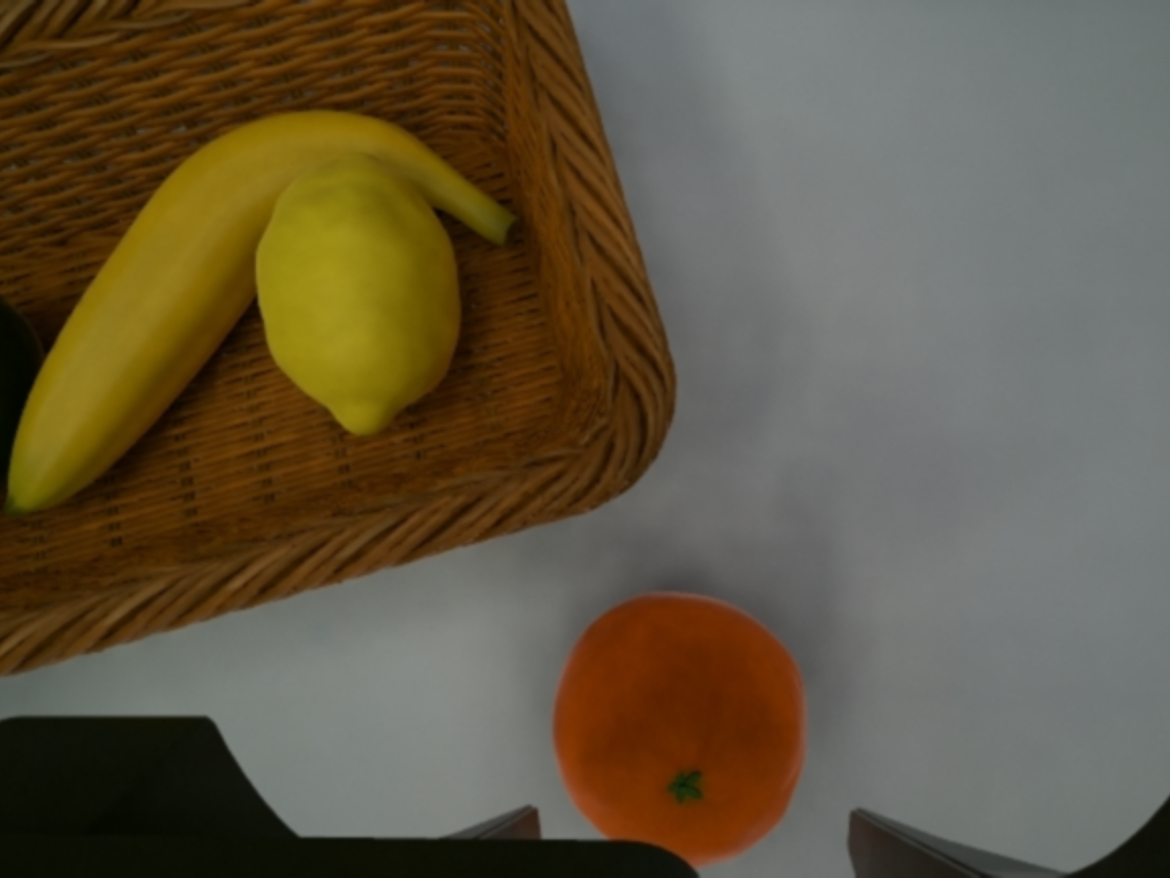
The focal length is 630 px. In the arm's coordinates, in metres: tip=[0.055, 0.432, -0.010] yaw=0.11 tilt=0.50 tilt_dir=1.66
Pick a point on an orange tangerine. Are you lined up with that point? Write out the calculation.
Orange tangerine: pixel (681, 769)
Spot straight below the gripper: (690, 801)
Gap right in the picture ≈ -0.002 m
Gap up in the picture ≈ 0.008 m
Picture right, in the arm's axes = (cos(yaw), sin(yaw)) = (cos(0.11), sin(0.11)) = (0.994, 0.110)
Picture up, in the arm's axes = (-sin(yaw), cos(yaw)) = (-0.110, 0.994)
Move = gap right · picture right + gap up · picture up = -0.002 · (0.994, 0.110) + 0.008 · (-0.110, 0.994) = (-0.003, 0.008) m
Goal = tip + move = (0.055, 0.432) + (-0.003, 0.008) = (0.052, 0.440) m
Distance to move = √((-0.003)² + 0.008²) = 0.009 m
Lined up (within 0.02 m)? 0.009 < 0.02, so yes
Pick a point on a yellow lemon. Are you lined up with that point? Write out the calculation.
Yellow lemon: pixel (344, 277)
Spot straight below the gripper: (690, 801)
Gap right in the picture ≈ -0.091 m
Gap up in the picture ≈ 0.135 m
Picture right, in the arm's axes = (cos(yaw), sin(yaw)) = (cos(0.11), sin(0.11)) = (0.994, 0.110)
Picture up, in the arm's axes = (-sin(yaw), cos(yaw)) = (-0.110, 0.994)
Move = gap right · picture right + gap up · picture up = -0.091 · (0.994, 0.110) + 0.135 · (-0.110, 0.994) = (-0.105, 0.124) m
Goal = tip + move = (0.055, 0.432) + (-0.105, 0.124) = (-0.050, 0.556) m
Distance to move = √((-0.105)² + 0.124²) = 0.162 m
Lined up (within 0.02 m)? 0.162 ≥ 0.02, so no
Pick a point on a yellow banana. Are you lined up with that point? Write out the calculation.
Yellow banana: pixel (161, 275)
Spot straight below the gripper: (690, 801)
Gap right in the picture ≈ -0.165 m
Gap up in the picture ≈ 0.149 m
Picture right, in the arm's axes = (cos(yaw), sin(yaw)) = (cos(0.11), sin(0.11)) = (0.994, 0.110)
Picture up, in the arm's axes = (-sin(yaw), cos(yaw)) = (-0.110, 0.994)
Move = gap right · picture right + gap up · picture up = -0.165 · (0.994, 0.110) + 0.149 · (-0.110, 0.994) = (-0.180, 0.130) m
Goal = tip + move = (0.055, 0.432) + (-0.180, 0.130) = (-0.125, 0.562) m
Distance to move = √((-0.180)² + 0.130²) = 0.222 m
Lined up (within 0.02 m)? 0.222 ≥ 0.02, so no
